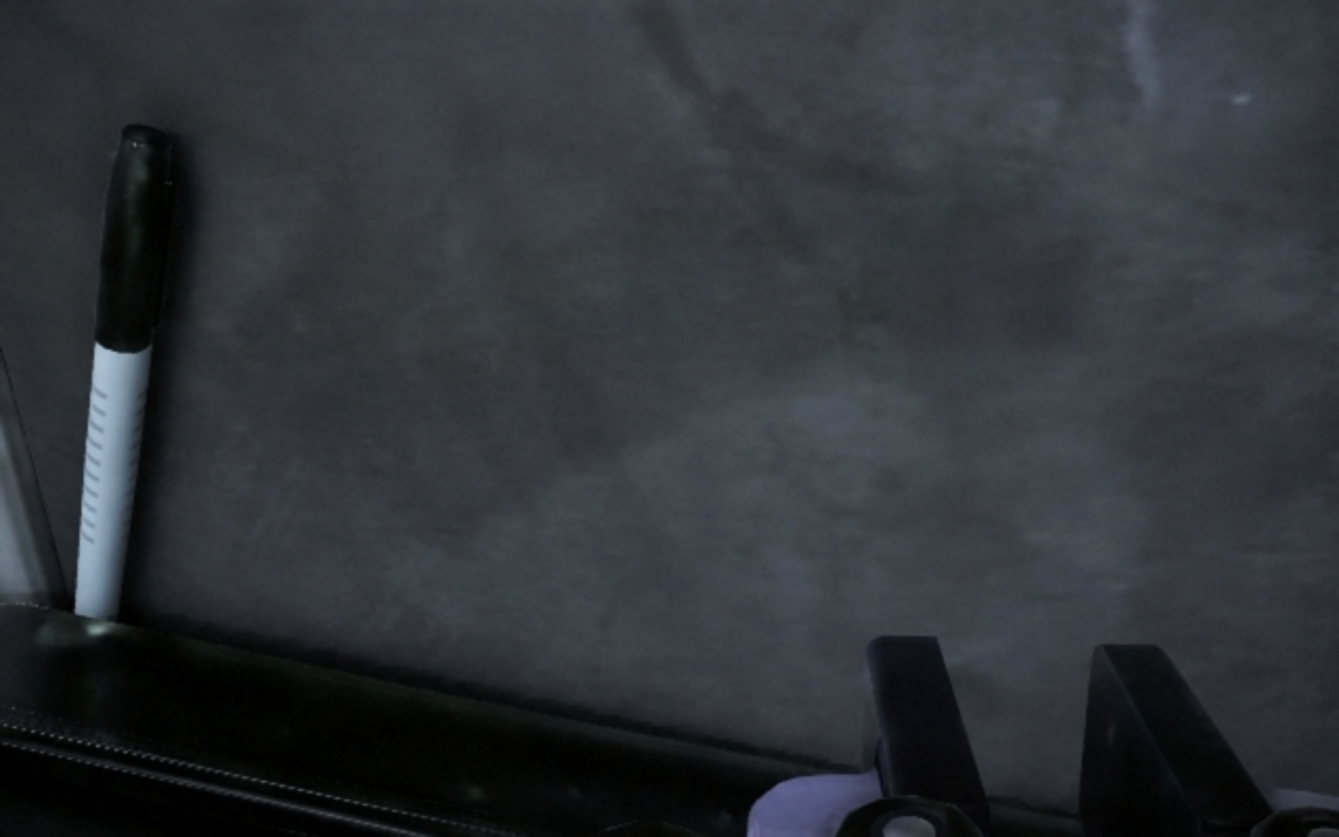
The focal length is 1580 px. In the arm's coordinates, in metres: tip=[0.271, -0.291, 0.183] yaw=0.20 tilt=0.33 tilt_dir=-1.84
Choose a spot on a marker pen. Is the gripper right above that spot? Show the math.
Marker pen: at (120, 448)
Spot straight below the gripper: (1014, 152)
Gap right in the image ≈ -0.186 m
Gap up in the image ≈ -0.084 m
Image right, in the arm's axes = (cos(yaw), sin(yaw)) = (cos(0.20), sin(0.20)) = (0.980, 0.199)
Image up, in the arm's axes = (-sin(yaw), cos(yaw)) = (-0.199, 0.980)
Move = gap right × image right + gap up × image up = -0.186 × (0.980, 0.199) + (-0.084) × (-0.199, 0.980) = (-0.166, -0.119) m
Target = tip + move = (0.271, -0.291) + (-0.166, -0.119) = (0.105, -0.410) m
Distance to move = √((-0.166)² + (-0.119)²) = 0.204 m
Lined up (within 0.02 m)? 0.204 ≥ 0.02, so no
